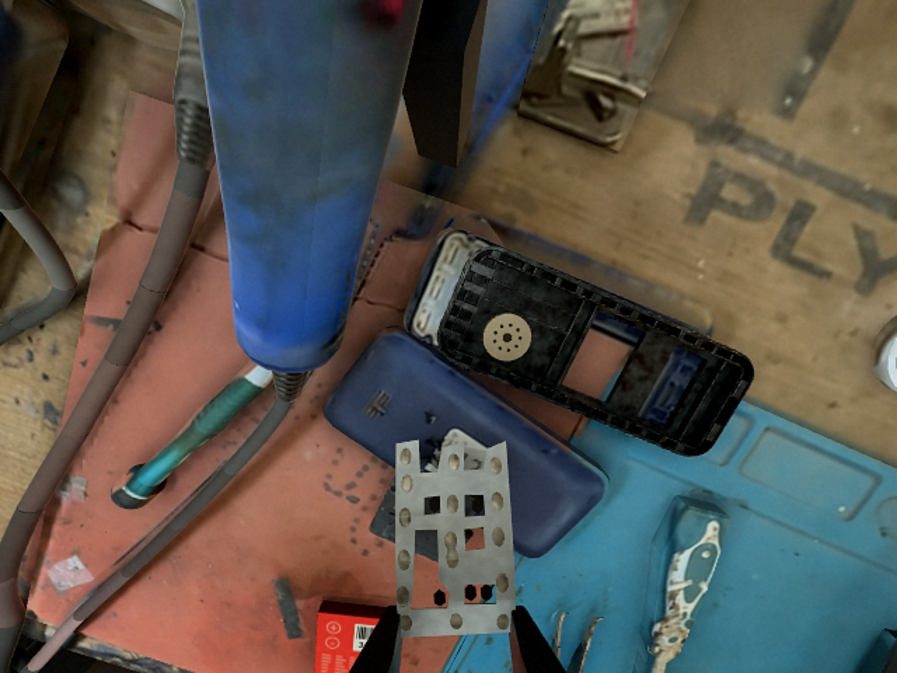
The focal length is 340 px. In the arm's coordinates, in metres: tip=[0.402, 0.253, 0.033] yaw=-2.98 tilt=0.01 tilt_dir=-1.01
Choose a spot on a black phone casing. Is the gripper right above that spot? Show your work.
Black phone casing: pixel (506, 318)
Going straight down, the gripper lands at: (452, 513)
Offset right in the image ~ 0.019 m
Offset up in the image ~ 0.081 m
Image right, in the arm's axes = (cos(yaw), sin(yaw)) = (cos(-2.98), sin(-2.98)) = (-0.987, -0.161)
Image up, in the arm's axes = (-sin(yaw), cos(yaw)) = (0.161, -0.987)
Move = offset right * image right + offset up * image up = 0.019 * (-0.987, -0.161) + 0.081 * (0.161, -0.987) = (-0.006, -0.083) m
Goal = tip + move = (0.402, 0.253) + (-0.006, -0.083) = (0.396, 0.170) m
Length of the move = sqrt((-0.006)**2 + (-0.083)**2) = 0.083 m
Lined up (within 0.02 m)? 0.083 >= 0.02, so no
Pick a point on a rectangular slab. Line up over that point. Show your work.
Rectangular slab: pixel (571, 90)
Going straight down, the gripper lands at: (452, 513)
Offset right in the image ~ 0.041 m
Offset up in the image ~ 0.159 m
Image right, in the arm's axes = (cos(yaw), sin(yaw)) = (cos(-2.98), sin(-2.98)) = (-0.987, -0.161)
Image up, in the arm's axes = (-sin(yaw), cos(yaw)) = (0.161, -0.987)
Move = offset right * image right + offset up * image up = 0.041 * (-0.987, -0.161) + 0.159 * (0.161, -0.987) = (-0.015, -0.164) m
Goal = tip + move = (0.402, 0.253) + (-0.015, -0.164) = (0.387, 0.089) m
Length of the move = sqrt((-0.015)**2 + (-0.164)**2) = 0.165 m
Lined up to begin with (within 0.02 m)? 0.165 >= 0.02, so no
